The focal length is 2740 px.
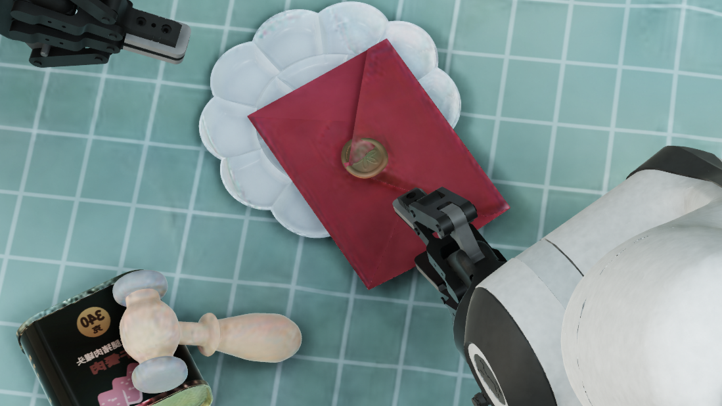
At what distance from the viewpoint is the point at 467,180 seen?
182.4cm

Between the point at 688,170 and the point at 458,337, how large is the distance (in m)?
0.23

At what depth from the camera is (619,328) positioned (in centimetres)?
119.5

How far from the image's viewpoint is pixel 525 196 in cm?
184.2

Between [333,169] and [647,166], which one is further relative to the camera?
[333,169]

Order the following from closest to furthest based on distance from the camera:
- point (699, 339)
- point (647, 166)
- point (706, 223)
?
point (699, 339) < point (706, 223) < point (647, 166)

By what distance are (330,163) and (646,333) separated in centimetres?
69.2

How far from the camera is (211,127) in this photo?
1871 mm

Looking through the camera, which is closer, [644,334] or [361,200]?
[644,334]

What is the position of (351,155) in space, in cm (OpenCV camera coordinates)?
(-0.7, -3.2, 182.7)

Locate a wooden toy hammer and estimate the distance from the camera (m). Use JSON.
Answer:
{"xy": [262, 341], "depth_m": 1.760}

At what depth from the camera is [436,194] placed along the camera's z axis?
171.5 centimetres

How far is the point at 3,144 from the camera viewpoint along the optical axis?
6.161ft

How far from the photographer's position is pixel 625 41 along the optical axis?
1.89 m

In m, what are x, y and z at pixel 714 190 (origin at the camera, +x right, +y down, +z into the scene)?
(0.184, -0.007, 1.421)

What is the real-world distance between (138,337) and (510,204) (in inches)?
11.16

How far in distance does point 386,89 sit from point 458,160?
0.07 m

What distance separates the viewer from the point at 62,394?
5.699ft
